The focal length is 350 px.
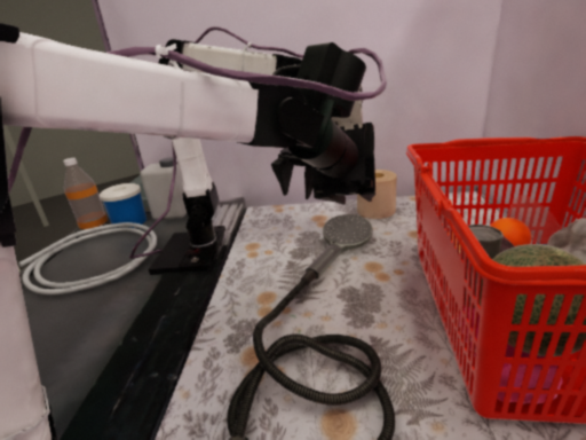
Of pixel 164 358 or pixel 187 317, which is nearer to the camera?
pixel 164 358

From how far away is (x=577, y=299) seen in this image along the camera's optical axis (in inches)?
14.46

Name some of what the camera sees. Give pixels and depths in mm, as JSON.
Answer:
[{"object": "drink bottle", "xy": [81, 190], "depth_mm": 1039}, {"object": "red shopping basket", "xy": [490, 327], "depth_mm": 361}, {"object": "dark grey shower hose", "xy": [240, 394], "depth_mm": 491}, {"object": "blue tub", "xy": [137, 212], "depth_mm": 1073}, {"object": "coiled white hose", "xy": [90, 281], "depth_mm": 808}]

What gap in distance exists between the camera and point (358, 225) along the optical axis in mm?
872

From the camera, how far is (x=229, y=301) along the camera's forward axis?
2.297 feet

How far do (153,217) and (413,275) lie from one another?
2.562 feet

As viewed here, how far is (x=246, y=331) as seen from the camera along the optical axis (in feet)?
2.03

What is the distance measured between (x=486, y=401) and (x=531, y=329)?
12.5cm

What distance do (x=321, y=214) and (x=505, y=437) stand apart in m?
0.69

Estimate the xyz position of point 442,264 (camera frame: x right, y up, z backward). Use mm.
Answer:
(225, -66, -535)

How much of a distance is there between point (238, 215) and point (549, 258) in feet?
2.73

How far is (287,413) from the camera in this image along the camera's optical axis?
47.3 cm

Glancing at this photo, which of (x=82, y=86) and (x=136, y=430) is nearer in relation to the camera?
(x=82, y=86)

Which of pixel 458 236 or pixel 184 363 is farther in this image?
pixel 184 363

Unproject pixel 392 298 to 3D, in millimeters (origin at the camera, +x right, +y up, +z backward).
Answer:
(186, -147, -665)

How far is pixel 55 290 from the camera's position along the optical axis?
777 mm

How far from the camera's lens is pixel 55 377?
1.874 feet

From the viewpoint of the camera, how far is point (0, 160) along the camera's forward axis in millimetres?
205
